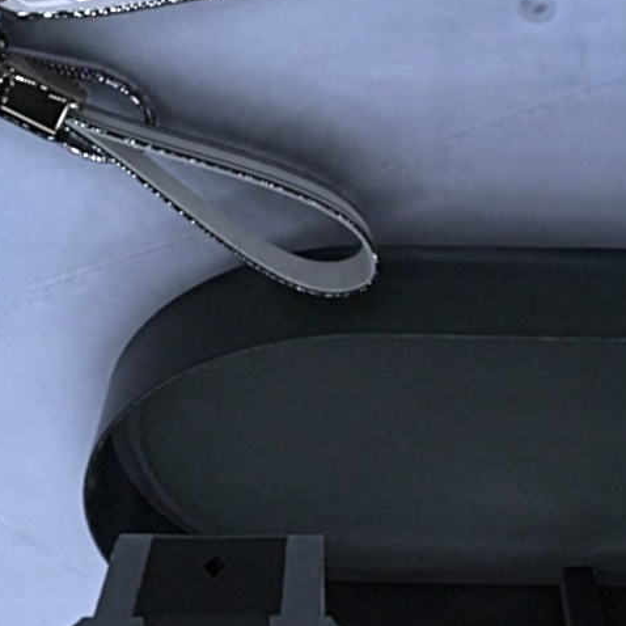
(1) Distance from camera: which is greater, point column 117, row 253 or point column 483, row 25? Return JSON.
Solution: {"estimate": "point column 117, row 253"}
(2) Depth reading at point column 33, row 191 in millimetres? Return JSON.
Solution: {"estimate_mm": 232}
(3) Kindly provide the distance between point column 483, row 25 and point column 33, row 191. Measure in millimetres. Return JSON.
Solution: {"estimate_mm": 108}
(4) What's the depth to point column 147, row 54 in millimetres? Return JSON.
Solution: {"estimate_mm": 205}
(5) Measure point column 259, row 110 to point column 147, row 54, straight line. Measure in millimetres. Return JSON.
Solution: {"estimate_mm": 26}
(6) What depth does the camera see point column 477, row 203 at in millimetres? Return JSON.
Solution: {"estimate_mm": 229}
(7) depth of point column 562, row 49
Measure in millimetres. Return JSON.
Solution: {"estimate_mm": 200}
